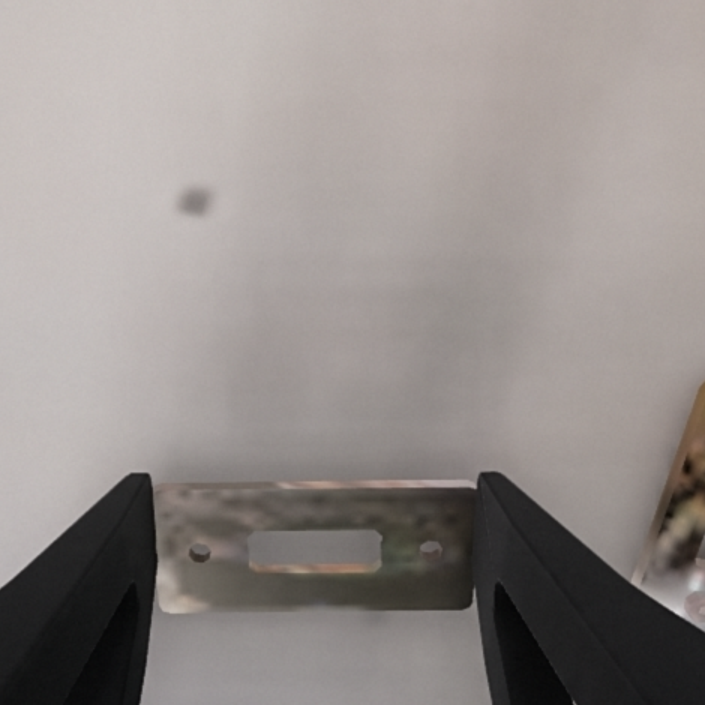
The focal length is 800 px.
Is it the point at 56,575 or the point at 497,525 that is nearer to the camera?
the point at 56,575

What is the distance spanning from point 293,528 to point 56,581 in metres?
0.042

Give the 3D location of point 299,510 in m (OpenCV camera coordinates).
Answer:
(-0.008, 0.022, 0.112)

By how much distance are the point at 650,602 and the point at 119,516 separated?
5.7 centimetres

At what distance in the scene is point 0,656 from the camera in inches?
2.53

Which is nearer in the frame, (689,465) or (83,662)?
(83,662)

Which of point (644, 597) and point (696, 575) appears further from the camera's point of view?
point (696, 575)

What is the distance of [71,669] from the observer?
0.075 meters

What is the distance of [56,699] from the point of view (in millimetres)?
71

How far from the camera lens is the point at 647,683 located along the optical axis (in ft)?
0.208

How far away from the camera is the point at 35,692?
66 millimetres

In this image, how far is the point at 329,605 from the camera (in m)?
0.117

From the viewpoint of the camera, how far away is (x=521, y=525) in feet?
0.302

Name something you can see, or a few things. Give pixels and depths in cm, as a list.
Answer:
- slotted metal plate (213,576): 11.5 cm

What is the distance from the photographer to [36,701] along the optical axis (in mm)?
67

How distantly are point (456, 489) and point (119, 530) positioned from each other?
0.152 ft

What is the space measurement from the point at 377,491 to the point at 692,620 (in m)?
0.073

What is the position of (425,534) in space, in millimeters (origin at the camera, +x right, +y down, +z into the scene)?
(10, 26, 114)
